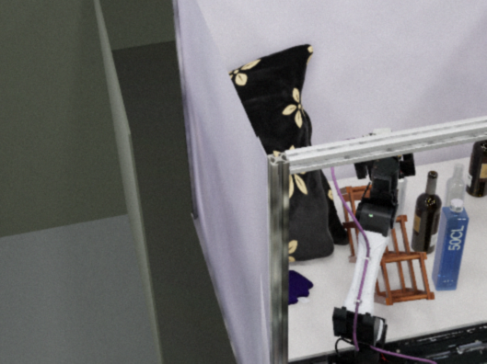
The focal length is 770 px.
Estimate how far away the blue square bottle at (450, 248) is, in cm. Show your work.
Actual span: about 7.5 cm
Edges: (436, 246), (463, 250)
Span in the image = sqrt((463 - 436)^2 + (250 - 246)^2) = 27 px
Distance = focal length * actual span / span in the image = 770 * 7.5 / 27 = 213.9 cm
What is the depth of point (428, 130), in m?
1.30
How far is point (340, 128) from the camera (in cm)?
259.8
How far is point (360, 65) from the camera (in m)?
2.47
